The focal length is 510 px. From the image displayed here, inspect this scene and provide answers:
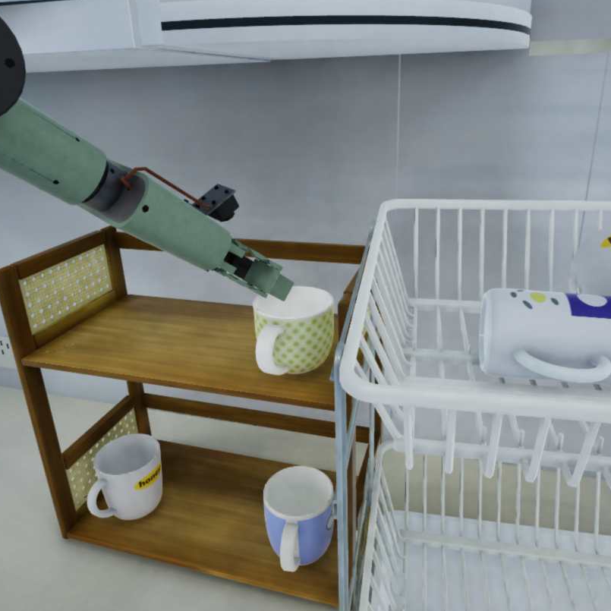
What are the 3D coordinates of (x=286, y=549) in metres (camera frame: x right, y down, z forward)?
(-0.020, 0.264, 0.575)

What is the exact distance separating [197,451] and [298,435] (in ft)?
0.552

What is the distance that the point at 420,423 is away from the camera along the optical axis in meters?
0.819

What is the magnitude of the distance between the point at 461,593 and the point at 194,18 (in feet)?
2.136

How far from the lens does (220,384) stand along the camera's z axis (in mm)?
531

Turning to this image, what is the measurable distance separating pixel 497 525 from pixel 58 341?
566 millimetres

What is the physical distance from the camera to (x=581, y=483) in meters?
0.757

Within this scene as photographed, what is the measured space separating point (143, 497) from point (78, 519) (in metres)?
0.106

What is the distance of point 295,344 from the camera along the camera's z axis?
0.508 meters

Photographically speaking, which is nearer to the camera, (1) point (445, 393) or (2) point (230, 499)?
(1) point (445, 393)

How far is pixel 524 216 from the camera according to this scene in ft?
2.130

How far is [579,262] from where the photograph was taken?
0.433 m

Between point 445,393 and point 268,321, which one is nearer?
point 445,393

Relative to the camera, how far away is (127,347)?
2.015 feet

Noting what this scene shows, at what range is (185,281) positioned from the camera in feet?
2.768

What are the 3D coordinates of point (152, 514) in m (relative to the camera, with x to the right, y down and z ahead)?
(-0.207, 0.284, 0.724)

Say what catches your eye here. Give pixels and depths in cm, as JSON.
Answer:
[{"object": "blue mug", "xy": [310, 502], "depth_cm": 68.8}, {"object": "green patterned mug", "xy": [290, 349], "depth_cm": 51.1}, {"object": "white mug", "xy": [532, 338], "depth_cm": 33.6}]
